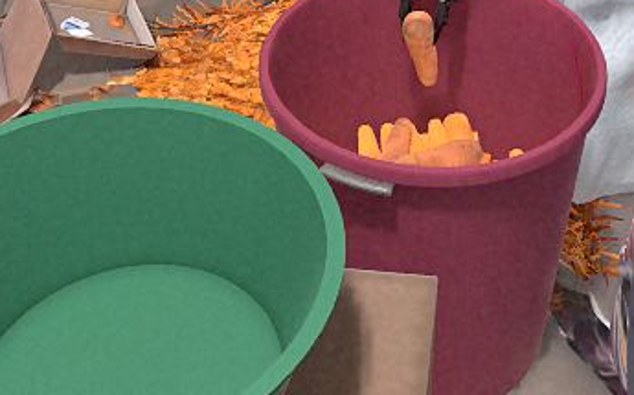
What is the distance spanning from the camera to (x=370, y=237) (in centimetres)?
119.6

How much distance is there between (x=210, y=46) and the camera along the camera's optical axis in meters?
2.15

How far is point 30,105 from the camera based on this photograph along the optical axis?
79.74 inches

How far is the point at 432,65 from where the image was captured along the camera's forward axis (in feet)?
4.49

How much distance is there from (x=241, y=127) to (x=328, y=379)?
246mm

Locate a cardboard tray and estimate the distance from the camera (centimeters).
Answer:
(19, 33), 209.4 centimeters

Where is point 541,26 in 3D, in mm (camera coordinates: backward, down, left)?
(-1343, -241, -315)

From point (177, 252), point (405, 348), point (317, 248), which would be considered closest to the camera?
point (317, 248)

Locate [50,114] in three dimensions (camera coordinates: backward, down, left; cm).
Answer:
(-93.8, -7.8, 24.6)

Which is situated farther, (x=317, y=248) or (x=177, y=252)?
(x=177, y=252)

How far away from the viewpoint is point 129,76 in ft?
6.83

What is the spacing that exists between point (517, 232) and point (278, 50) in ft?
1.29

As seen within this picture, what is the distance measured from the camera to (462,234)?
1.16 metres

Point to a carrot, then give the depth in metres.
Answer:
(427,72), 1.379 metres

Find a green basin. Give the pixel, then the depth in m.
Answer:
(35, 256), 0.981 m

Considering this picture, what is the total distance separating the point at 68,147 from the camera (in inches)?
37.48

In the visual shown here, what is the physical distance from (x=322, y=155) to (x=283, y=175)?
23.2cm

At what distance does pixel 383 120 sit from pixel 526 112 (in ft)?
0.77

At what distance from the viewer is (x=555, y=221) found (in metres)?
1.25

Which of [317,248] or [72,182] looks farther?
[72,182]
